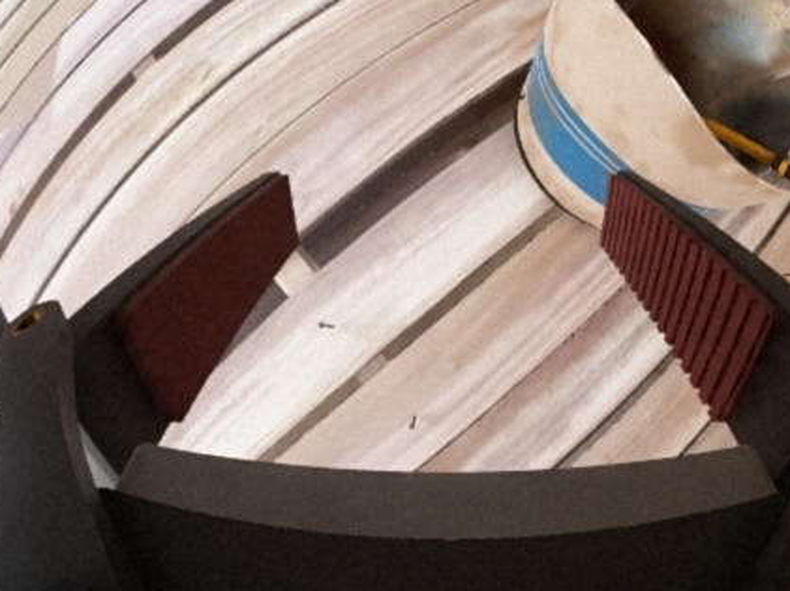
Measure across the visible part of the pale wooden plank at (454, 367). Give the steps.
True size ~ 6.9 cm
Opposite edges: (424, 331), (489, 407)
Apparent size = sqrt((489 - 424)**2 + (407 - 331)**2) = 100 px
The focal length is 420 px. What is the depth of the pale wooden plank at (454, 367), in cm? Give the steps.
Distance = focal length * true size / apparent size = 420 * 6.9 / 100 = 29.0 cm
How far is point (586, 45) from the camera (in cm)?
14.5
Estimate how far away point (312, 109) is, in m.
0.26
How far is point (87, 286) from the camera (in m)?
0.24
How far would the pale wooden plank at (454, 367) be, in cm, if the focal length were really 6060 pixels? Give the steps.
Distance = focal length * true size / apparent size = 6060 * 6.9 / 100 = 418.1 cm
